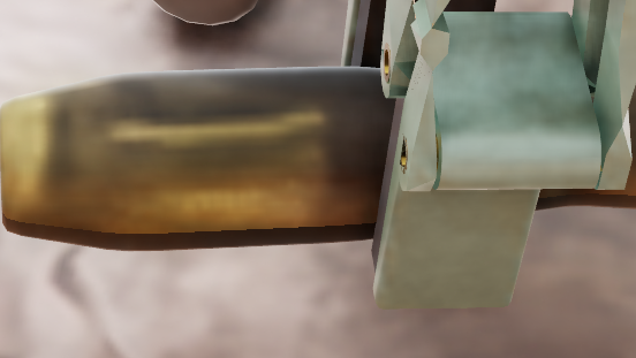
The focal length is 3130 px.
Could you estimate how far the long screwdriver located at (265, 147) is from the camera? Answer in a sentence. In this image, the depth of the long screwdriver located at (265, 147) is roughly 0.507 meters.
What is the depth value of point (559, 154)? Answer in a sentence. Looking through the camera, point (559, 154) is about 0.455 meters away.
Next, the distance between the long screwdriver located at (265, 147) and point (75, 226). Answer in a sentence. The actual distance between the long screwdriver located at (265, 147) and point (75, 226) is close to 0.034 meters.
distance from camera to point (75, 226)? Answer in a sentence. In this image, the depth of point (75, 226) is roughly 0.510 meters.
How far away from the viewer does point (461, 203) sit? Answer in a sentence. Point (461, 203) sits 0.493 meters from the camera.
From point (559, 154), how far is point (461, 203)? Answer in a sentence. The Euclidean distance from point (559, 154) to point (461, 203) measures 0.041 meters.
